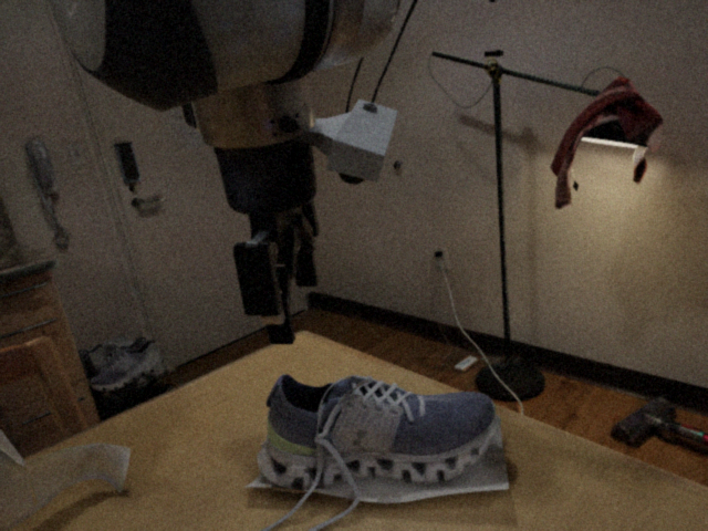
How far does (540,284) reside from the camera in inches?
80.36

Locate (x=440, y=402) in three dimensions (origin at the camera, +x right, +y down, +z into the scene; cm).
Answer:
(9.5, 15.0, 55.1)

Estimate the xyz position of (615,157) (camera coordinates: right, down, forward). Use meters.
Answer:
(0.883, -0.364, 1.694)

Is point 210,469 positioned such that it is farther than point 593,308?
No

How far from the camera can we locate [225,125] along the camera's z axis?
0.35 meters

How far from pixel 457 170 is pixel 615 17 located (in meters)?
0.79

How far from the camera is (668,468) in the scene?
5.000 feet

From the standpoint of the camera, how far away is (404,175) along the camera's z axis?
238.9 centimetres

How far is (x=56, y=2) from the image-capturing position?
0.21 m

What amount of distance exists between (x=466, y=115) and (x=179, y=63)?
6.520 ft

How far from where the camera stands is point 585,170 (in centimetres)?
177.8

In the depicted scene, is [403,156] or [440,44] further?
[403,156]

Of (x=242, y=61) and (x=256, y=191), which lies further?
(x=256, y=191)

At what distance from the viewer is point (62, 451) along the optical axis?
1.824ft

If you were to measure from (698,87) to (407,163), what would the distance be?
1.16 m

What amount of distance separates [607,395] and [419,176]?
119.7cm

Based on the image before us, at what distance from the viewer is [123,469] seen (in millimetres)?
590
